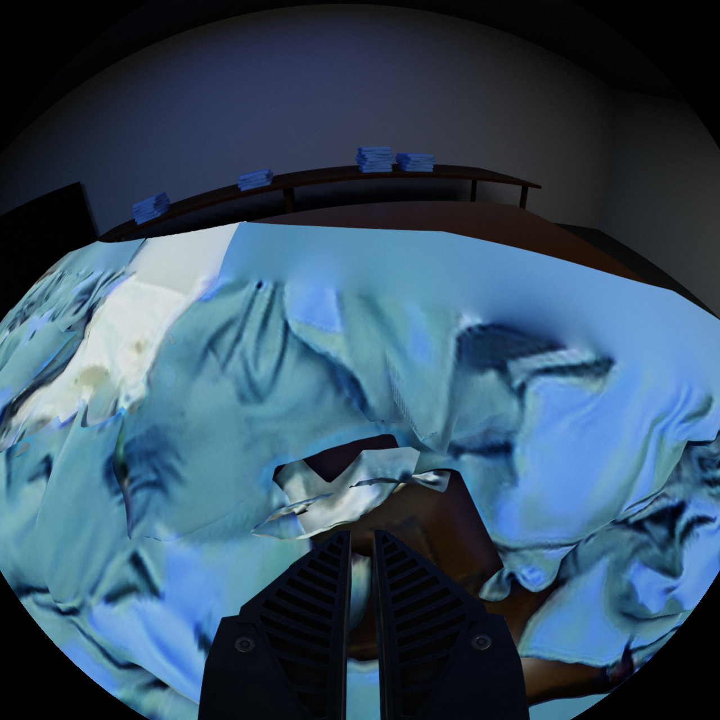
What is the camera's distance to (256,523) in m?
0.187

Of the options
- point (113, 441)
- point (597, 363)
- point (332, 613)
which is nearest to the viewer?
point (332, 613)

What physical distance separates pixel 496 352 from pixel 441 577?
0.166 m

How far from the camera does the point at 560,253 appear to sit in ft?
2.239

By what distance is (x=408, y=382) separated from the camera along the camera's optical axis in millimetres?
169

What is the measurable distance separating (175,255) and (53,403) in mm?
247

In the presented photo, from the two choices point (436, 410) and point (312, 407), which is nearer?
point (436, 410)

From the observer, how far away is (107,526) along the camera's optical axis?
129mm

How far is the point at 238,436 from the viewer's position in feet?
0.711

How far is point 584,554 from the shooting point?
148 millimetres

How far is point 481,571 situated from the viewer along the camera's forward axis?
181mm

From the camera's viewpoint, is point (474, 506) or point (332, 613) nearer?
point (332, 613)

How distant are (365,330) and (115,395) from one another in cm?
23.8

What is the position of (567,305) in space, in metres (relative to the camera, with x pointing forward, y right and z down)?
(0.163, 0.146, -0.039)

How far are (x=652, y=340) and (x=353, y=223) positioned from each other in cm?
88.3

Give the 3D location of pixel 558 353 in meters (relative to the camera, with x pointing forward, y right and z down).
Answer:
(0.154, 0.128, -0.004)

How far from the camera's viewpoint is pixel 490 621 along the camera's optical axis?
0.043 meters
